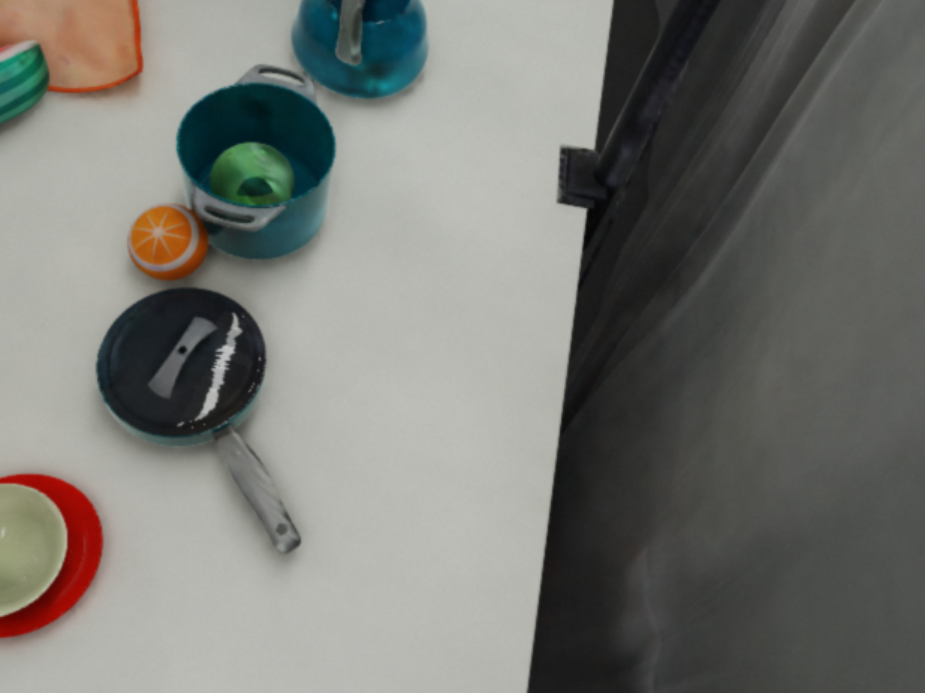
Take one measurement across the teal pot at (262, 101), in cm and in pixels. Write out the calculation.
Physical span ≈ 13.9 cm
Opposite edges: (243, 76), (277, 257)
Span in pixels = √((277 - 243)² + (257 - 76)²) = 184 px
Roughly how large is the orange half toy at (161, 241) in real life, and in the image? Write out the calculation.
Physical span ≈ 5.7 cm
Opposite edges: (127, 241), (208, 241)
Span in pixels = 208 - 127 = 81 px
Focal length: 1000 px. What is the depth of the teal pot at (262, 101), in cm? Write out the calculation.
Distance = focal length × physical span / span in pixels = 1000 × 13.9 / 184 = 75.5 cm
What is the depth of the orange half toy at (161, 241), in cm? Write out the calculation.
Distance = focal length × physical span / span in pixels = 1000 × 5.7 / 81 = 70.4 cm
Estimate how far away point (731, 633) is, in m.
0.623
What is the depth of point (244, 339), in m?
0.708
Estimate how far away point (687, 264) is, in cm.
95.1
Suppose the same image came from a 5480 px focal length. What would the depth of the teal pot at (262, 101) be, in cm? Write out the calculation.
Distance = focal length × physical span / span in pixels = 5480 × 13.9 / 184 = 414.0 cm
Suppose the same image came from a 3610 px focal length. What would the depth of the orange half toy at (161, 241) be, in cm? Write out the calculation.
Distance = focal length × physical span / span in pixels = 3610 × 5.7 / 81 = 254.0 cm
